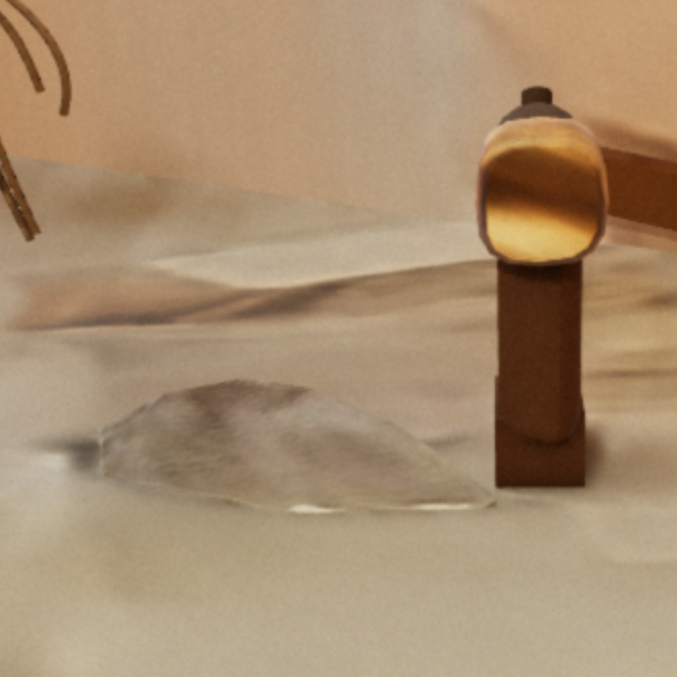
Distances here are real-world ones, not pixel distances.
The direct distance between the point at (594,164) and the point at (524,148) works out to 3.6 centimetres.
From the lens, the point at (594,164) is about 77.9 centimetres away.
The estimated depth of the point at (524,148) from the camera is 77.9 centimetres.
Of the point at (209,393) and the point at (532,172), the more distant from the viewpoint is the point at (209,393).
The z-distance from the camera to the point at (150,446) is 91.1 centimetres.
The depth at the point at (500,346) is 85.0 centimetres.
